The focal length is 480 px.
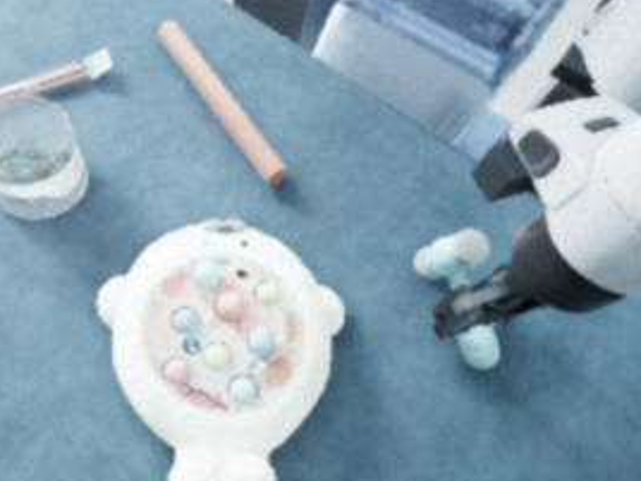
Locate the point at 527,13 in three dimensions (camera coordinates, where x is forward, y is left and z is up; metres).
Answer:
(0.740, -0.241, 0.276)

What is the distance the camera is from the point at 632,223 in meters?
0.287

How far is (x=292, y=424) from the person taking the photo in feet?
1.225

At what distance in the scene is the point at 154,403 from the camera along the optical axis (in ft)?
1.135

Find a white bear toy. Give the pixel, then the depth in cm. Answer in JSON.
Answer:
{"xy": [206, 357], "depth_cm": 37.0}

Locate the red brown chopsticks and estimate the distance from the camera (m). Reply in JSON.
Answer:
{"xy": [44, 87], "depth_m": 0.511}

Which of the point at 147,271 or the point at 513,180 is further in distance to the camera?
the point at 147,271

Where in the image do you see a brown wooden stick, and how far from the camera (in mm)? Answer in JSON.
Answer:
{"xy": [171, 34], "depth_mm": 571}

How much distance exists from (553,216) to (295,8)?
0.630m

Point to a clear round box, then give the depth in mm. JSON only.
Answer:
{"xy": [44, 163], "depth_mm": 402}

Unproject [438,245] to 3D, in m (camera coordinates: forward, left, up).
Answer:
(0.484, -0.097, -0.013)

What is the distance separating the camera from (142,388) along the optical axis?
34.9 centimetres

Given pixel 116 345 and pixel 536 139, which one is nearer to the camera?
pixel 536 139

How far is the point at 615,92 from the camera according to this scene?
687mm

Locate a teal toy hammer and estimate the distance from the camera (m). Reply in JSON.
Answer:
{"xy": [443, 259], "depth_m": 0.477}

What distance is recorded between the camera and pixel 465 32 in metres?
0.775

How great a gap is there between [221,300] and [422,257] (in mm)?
220

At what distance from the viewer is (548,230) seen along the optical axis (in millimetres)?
344

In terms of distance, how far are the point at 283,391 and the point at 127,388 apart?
12.8cm

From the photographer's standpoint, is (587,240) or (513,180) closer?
(587,240)

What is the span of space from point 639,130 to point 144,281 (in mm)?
336

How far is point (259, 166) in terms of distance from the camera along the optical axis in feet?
1.699
